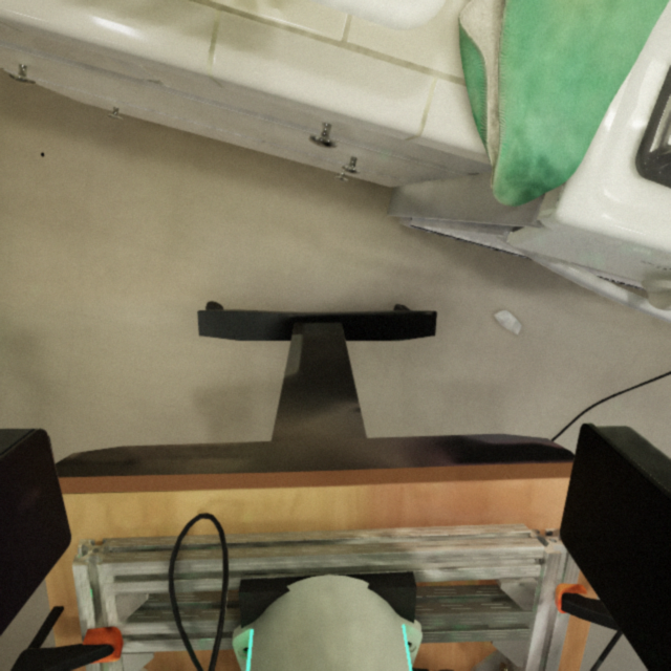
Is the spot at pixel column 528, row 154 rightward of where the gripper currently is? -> yes
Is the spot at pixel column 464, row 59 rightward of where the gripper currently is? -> yes
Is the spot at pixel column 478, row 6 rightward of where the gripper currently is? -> yes
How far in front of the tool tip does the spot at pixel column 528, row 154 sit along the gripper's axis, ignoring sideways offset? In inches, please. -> 11.4 inches forward.
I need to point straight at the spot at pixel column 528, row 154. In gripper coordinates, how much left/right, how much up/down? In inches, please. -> The gripper should go 5.7 inches right and 2.7 inches up.
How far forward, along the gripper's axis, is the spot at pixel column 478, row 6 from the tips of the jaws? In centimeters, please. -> 29.3 centimeters or so.
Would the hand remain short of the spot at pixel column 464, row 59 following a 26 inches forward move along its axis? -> no
